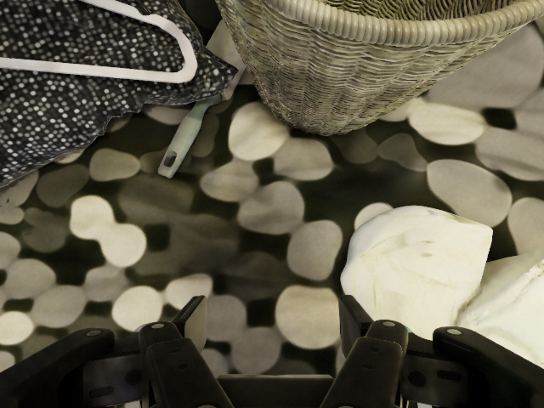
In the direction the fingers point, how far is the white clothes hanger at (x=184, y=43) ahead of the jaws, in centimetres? 19 centimetres.
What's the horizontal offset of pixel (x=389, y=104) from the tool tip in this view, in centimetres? Right 10 centimetres.
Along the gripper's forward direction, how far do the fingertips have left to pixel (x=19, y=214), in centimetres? 23 centimetres.
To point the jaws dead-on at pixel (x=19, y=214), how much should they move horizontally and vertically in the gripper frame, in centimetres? Left 31 centimetres, up 4 centimetres.
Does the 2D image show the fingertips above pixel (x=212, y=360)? Yes.
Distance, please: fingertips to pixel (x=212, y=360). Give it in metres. 0.24 metres.
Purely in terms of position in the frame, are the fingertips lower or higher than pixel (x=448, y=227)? Lower.
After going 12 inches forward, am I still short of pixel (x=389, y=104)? No.
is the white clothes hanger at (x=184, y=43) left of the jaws Yes.
